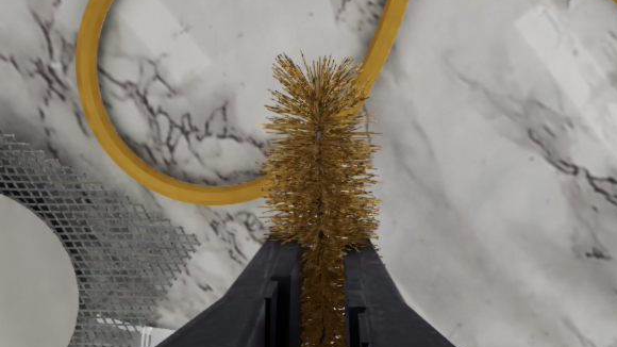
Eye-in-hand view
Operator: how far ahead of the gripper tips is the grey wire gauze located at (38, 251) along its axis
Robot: 5.3 centimeters along the approach axis.
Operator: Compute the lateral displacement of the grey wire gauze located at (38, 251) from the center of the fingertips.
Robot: Just about 9.6 centimeters to the left.
